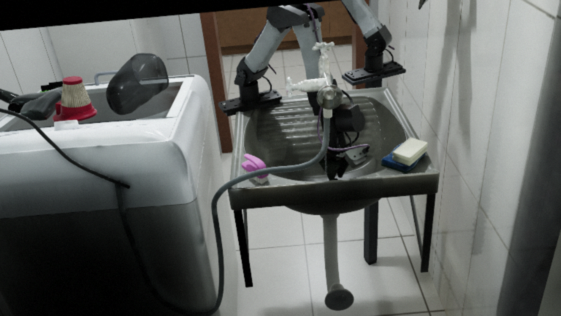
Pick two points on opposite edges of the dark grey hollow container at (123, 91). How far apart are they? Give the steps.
True span ~ 12.7 cm
Edges: (123, 65), (148, 101)
Apparent span = sqrt((148 - 123)**2 + (101 - 65)**2) = 44 px
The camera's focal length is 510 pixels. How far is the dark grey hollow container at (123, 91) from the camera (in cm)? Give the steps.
Depth = focal length * true span / apparent span = 510 * 12.7 / 44 = 147.2 cm
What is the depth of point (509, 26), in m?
1.23
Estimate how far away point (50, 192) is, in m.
1.25
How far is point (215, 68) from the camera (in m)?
2.86
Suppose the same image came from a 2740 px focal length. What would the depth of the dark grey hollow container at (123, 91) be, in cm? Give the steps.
Depth = focal length * true span / apparent span = 2740 * 12.7 / 44 = 790.9 cm
